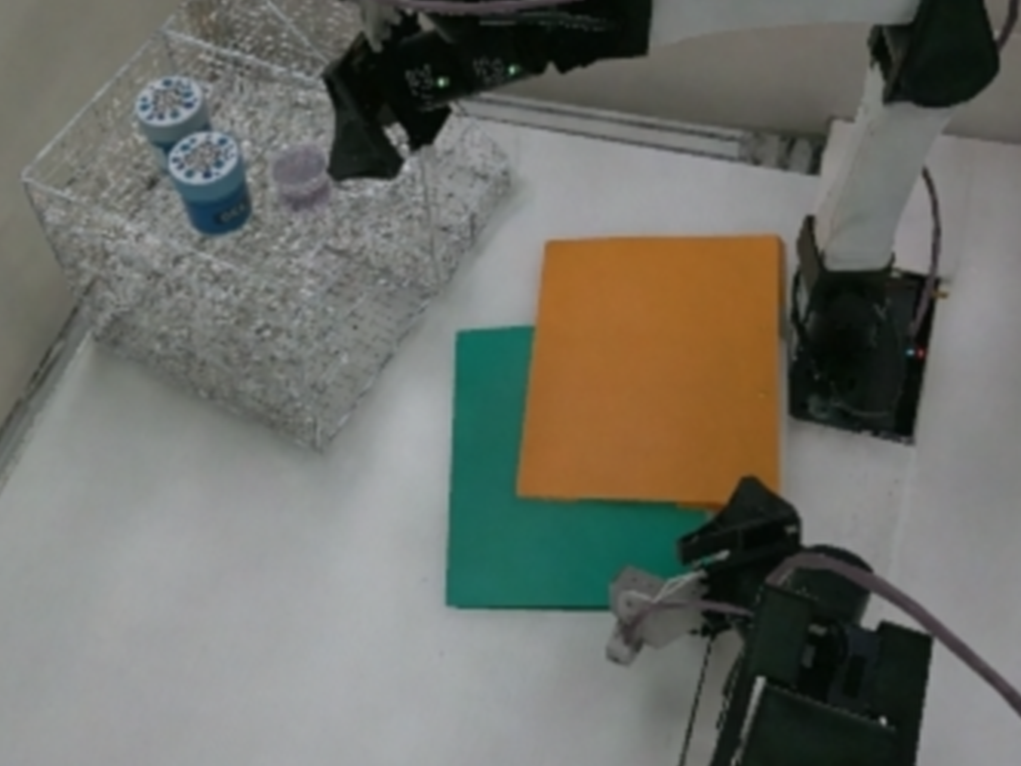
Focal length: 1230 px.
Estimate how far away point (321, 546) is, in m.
1.170
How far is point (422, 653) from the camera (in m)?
1.097
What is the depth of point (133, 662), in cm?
113.4
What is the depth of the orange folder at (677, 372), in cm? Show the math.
True size ≈ 24.2 cm
Edges: (529, 374), (787, 371)
Size in pixels = √((787 − 529)² + (374 − 371)²) = 258 px
Depth = focal length × true size / size in pixels = 1230 × 24.2 / 258 = 115.4 cm
